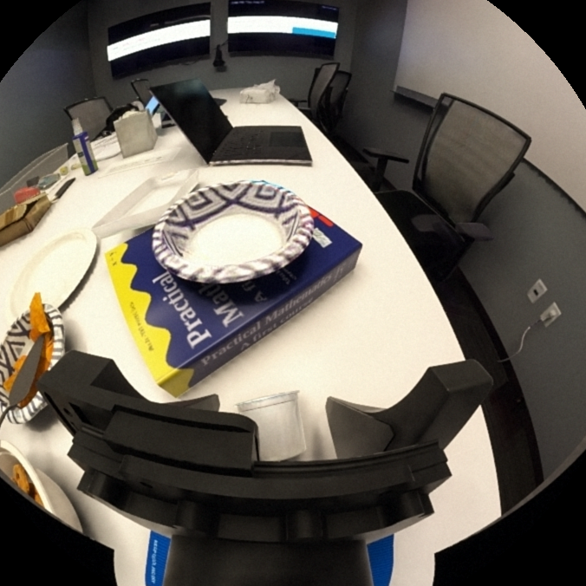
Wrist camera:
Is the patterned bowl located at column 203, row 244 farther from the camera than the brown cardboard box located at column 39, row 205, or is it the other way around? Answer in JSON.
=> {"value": "brown cardboard box"}
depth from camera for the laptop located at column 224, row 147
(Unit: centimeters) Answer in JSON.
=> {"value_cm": 50.8}
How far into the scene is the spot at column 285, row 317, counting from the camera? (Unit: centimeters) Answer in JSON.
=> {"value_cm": 22.6}
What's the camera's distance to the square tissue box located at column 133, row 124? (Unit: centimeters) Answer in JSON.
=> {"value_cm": 47.0}
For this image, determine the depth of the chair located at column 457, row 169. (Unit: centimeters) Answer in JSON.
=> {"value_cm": 80.8}
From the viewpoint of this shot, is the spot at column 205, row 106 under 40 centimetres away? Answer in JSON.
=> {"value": false}
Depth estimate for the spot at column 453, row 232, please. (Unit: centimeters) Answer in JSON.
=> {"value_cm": 90.1}
